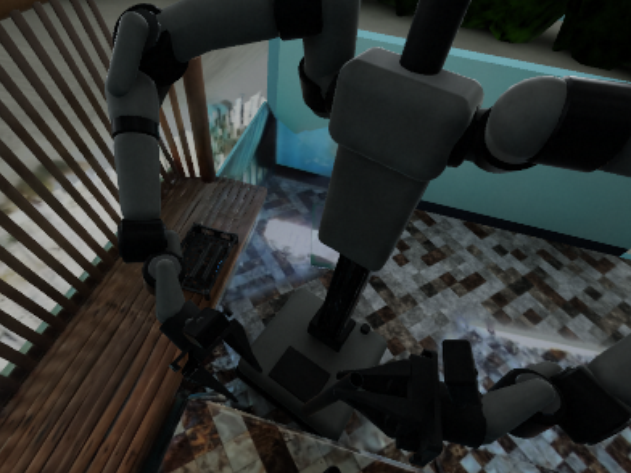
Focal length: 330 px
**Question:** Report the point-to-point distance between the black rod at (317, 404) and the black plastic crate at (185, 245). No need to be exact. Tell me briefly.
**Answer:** My estimate is 0.83 m.

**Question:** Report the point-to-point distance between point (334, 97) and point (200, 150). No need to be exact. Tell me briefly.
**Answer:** My estimate is 0.84 m.

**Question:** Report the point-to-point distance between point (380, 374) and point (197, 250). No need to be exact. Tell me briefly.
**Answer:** My estimate is 0.89 m.

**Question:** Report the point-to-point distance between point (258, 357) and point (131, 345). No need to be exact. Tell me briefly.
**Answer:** My estimate is 0.53 m.

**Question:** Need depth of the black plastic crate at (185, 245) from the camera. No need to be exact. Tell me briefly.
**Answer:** Roughly 1.08 m.

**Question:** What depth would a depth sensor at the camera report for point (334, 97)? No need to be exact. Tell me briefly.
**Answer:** It's 0.52 m away.

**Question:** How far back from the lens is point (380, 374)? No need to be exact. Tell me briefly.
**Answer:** It's 0.35 m away.

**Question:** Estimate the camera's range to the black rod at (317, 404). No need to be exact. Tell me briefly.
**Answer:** 0.40 m from the camera.

